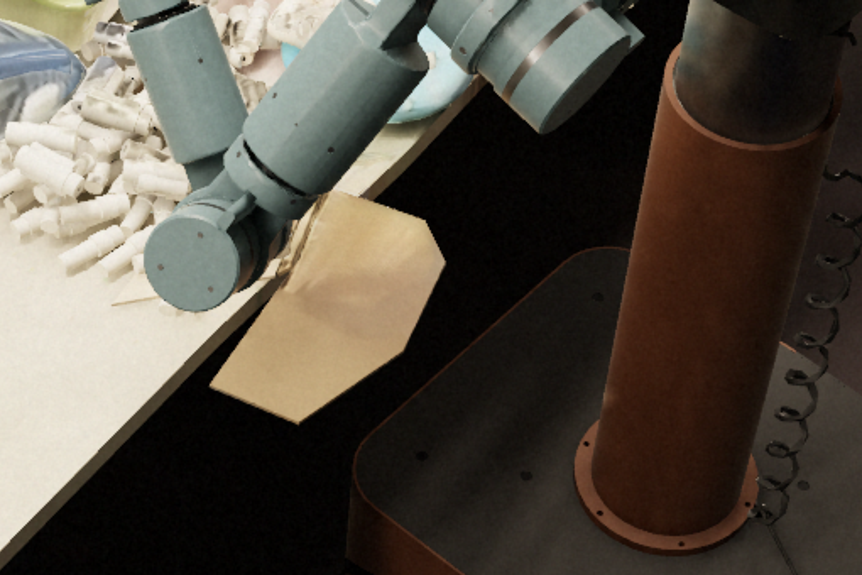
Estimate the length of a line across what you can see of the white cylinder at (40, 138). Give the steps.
Real size ≈ 6.3 cm
Endpoints: (5, 134), (77, 144)
Size in pixels = √((77 - 5)² + (144 - 134)²) = 73 px
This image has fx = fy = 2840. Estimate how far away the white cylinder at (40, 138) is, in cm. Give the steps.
Distance from the camera = focal length × real size / size in pixels = 2840 × 6.3 / 73 = 245.1 cm
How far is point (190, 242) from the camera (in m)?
2.052
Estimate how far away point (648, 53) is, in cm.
372.3
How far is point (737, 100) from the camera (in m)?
2.401
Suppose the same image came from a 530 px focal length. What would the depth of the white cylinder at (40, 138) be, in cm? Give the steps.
Distance from the camera = focal length × real size / size in pixels = 530 × 6.3 / 73 = 45.7 cm
